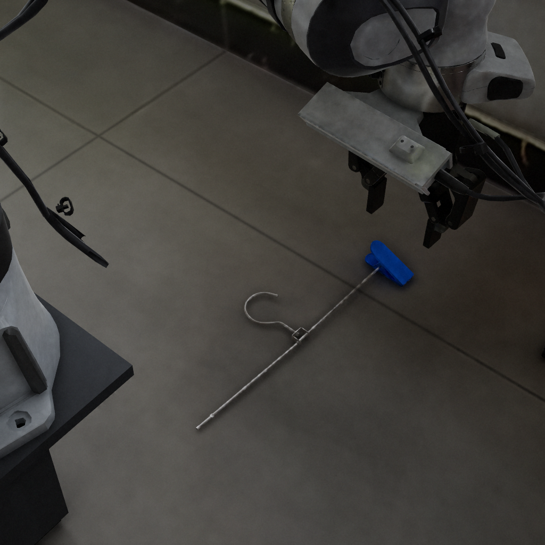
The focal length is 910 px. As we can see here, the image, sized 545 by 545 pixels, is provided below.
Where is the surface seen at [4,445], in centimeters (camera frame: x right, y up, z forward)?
(-17.9, -11.6, 60.9)

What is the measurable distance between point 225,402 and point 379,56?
374 millimetres

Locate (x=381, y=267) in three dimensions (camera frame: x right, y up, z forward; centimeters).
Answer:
(12.0, 0.6, 100.0)

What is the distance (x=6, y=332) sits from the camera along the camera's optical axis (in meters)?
0.58

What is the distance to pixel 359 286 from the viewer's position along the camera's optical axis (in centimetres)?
98.0

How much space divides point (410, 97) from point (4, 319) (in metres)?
0.38

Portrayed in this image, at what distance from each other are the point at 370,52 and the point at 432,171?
11.0cm

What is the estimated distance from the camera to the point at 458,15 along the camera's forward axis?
0.70 m

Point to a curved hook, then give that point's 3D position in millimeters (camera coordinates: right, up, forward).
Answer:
(294, 338), at (22, -68, 935)

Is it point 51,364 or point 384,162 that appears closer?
point 51,364

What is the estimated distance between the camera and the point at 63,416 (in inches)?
25.03

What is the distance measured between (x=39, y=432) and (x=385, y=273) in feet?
1.59

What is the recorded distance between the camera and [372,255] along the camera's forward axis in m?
1.02

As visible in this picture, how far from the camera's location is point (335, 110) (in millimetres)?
771

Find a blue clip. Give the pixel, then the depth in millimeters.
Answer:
(387, 263), 993 millimeters

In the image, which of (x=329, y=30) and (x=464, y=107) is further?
(x=464, y=107)

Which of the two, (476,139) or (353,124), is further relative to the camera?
(353,124)

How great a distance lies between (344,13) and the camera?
650 millimetres

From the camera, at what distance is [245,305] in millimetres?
967
